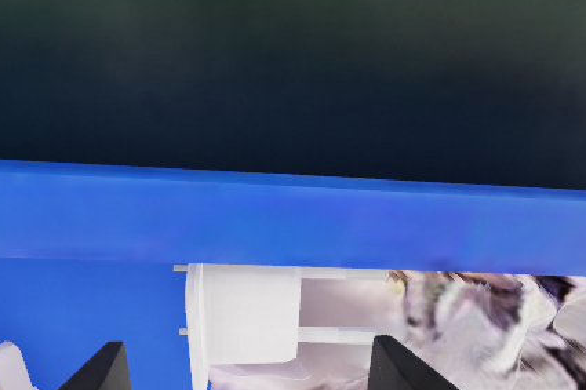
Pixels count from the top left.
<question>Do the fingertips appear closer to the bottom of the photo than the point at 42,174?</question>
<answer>yes</answer>
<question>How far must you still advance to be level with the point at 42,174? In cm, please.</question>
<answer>1.0 centimeters</answer>
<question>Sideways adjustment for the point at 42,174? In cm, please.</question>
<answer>3.5 centimeters to the left</answer>
